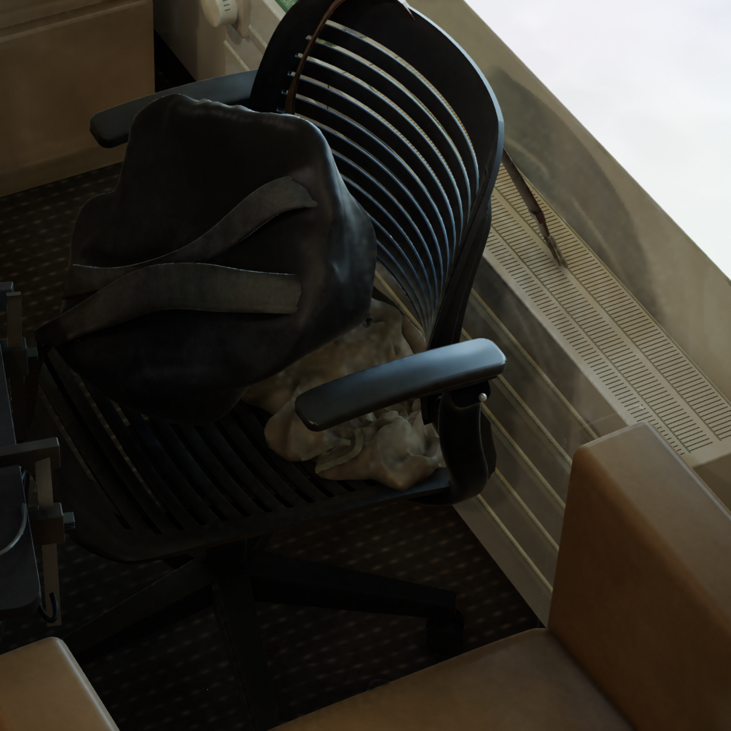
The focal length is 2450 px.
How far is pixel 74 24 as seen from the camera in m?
3.62

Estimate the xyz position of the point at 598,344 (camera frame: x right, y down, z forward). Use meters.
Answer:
(0.264, -0.024, 2.772)

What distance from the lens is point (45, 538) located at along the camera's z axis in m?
2.45

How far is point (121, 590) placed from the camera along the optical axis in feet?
10.51

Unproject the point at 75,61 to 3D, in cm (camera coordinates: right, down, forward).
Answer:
(-43.5, -45.4, 366.3)

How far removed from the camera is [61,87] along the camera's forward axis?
3.68 meters

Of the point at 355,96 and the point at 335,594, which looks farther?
the point at 335,594

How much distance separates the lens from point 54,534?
2448 millimetres

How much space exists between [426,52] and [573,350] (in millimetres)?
374

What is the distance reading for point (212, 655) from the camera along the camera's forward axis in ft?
10.27

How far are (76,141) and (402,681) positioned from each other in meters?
1.38

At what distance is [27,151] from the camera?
372.6 cm

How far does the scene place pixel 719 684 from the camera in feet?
7.92

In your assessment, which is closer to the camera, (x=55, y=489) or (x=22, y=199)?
(x=55, y=489)

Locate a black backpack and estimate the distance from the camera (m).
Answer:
[229, 197], 2.645 m

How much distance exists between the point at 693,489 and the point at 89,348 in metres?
0.71

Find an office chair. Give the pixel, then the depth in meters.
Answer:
(218, 499), 2.773 meters

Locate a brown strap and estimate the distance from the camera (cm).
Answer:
(510, 169), 280.9 cm

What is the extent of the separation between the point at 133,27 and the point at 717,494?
138.5 centimetres

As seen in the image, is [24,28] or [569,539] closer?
[569,539]
